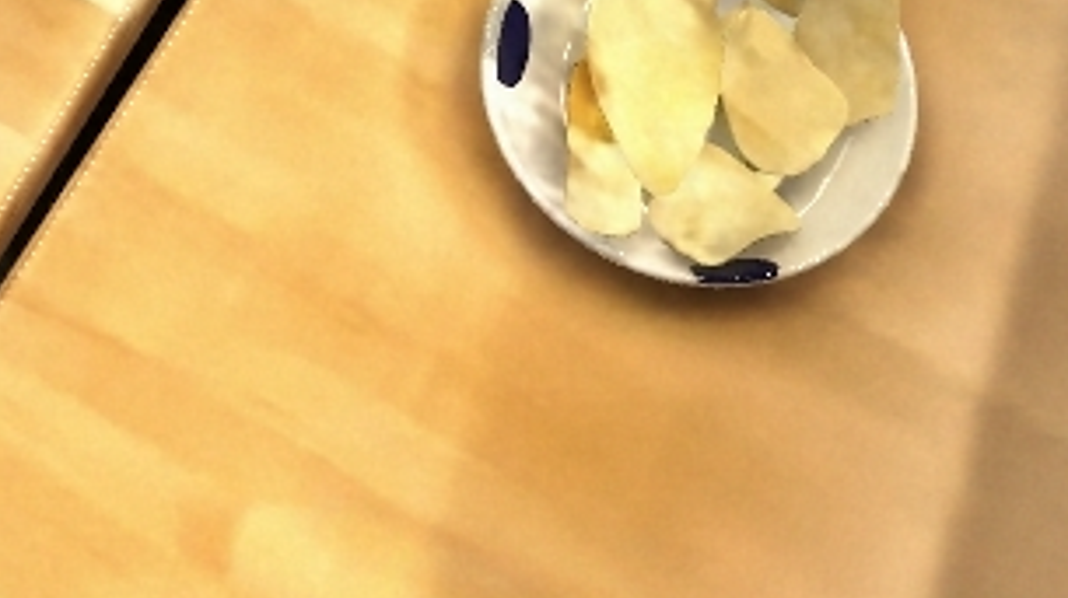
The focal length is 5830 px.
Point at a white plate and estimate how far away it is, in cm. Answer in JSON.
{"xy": [534, 120], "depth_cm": 181.6}
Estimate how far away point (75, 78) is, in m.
1.820
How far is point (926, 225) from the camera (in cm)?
183.0
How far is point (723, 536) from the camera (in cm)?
177.6
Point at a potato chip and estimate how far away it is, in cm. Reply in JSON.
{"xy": [852, 47], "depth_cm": 183.2}
